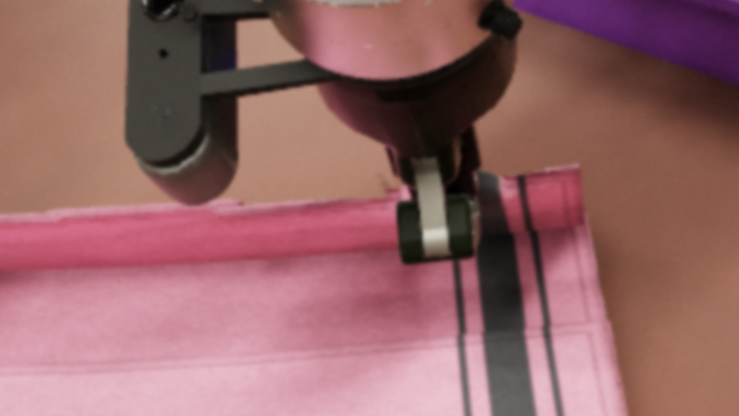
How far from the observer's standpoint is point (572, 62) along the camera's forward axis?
90.2 cm

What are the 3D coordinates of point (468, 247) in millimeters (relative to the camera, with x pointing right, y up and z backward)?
(36, -14, -583)

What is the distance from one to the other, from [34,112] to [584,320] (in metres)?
0.37

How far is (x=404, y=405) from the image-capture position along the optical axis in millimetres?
679

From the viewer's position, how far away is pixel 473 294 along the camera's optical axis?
735 mm

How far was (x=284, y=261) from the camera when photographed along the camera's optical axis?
0.78 metres

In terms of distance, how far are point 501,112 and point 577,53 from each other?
72 mm

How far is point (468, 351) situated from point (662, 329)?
0.09m

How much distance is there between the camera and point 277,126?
0.88 m

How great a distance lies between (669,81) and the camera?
34.45 inches

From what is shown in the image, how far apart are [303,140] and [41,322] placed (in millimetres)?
184

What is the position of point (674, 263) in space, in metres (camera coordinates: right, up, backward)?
(0.142, -0.026, -0.748)

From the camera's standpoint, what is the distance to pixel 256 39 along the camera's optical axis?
0.96 metres

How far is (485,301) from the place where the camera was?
73.1cm

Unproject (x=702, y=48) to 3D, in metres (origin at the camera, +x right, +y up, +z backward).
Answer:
(0.181, 0.087, -0.867)

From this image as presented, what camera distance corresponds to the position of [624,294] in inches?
28.93
